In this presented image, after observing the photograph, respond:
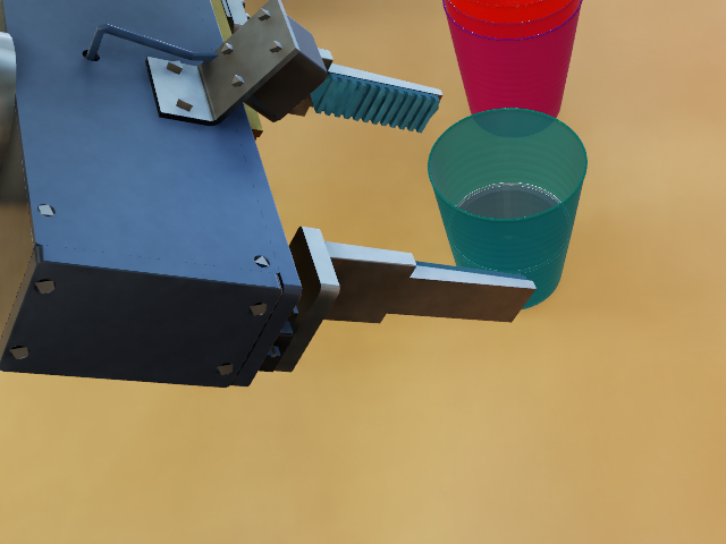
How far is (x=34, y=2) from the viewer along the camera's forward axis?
38.6 cm

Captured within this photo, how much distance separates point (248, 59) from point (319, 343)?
0.28 m

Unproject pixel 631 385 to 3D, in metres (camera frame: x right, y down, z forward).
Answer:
(0.128, 0.055, 0.605)

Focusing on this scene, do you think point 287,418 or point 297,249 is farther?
point 287,418

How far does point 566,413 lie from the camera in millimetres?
599

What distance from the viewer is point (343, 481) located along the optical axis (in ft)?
1.93

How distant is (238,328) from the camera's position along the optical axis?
1.140 ft

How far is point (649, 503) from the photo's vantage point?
0.56 meters

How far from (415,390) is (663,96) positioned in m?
0.24

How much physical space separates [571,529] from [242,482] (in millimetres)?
154

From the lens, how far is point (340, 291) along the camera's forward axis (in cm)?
38.6

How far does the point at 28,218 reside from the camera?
322 mm

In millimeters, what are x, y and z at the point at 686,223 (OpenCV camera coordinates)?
(171, -25, 667)

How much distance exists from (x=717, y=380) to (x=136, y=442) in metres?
0.28

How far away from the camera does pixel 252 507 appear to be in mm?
584

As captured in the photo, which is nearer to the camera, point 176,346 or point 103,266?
point 103,266

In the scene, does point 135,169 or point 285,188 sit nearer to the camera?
point 135,169
